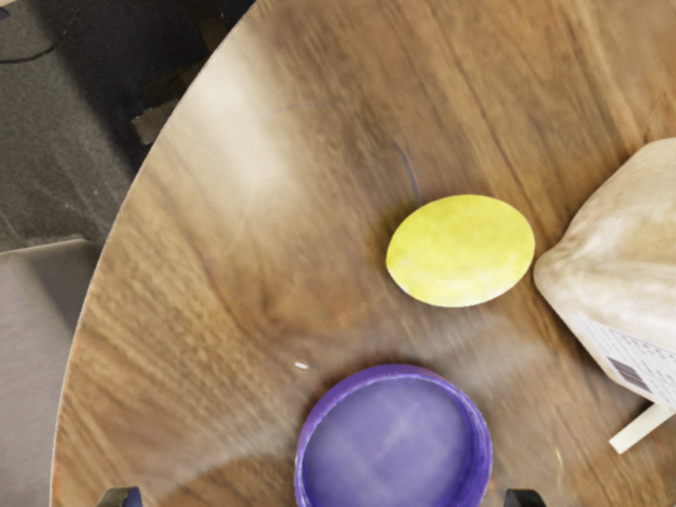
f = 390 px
Pixel [3, 440] nearer to the lens than the lemon seen at [440, 251]? Reply YES or NO.

NO.

Compare the depth of the large wooden spoon seen at [654, 419] and pixel [504, 141]. Which is farther?

Farther: the large wooden spoon seen at [654, 419]

From where this photo was taken, how far away is pixel [664, 366]?

Somewhere near 14.7 cm.

Estimate the camera's range to pixel [626, 415].

About 21.7 cm from the camera.

In the actual world, pixel [664, 366] is how far from pixel [265, 467]?

approx 17.3 cm

Distance, pixel [3, 440] to the large wooden spoon seen at [654, 419]?

Estimated: 104.9 cm.

